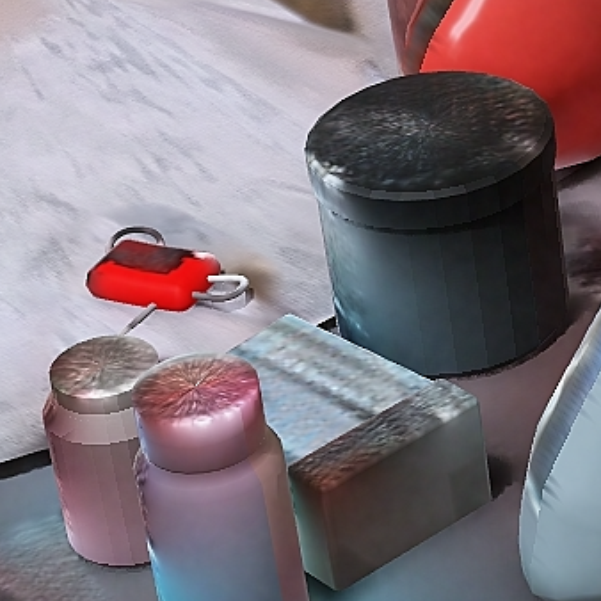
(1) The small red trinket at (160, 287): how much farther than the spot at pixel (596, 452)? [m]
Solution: 0.24
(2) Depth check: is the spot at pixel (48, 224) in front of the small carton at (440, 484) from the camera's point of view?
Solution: Nope.
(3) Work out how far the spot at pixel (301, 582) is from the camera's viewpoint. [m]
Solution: 1.40
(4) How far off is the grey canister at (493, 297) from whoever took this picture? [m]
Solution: 1.54
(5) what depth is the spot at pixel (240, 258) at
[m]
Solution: 1.66
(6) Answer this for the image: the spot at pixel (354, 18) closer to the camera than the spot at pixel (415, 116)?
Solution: Nope.
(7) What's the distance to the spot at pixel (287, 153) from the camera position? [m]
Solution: 1.73
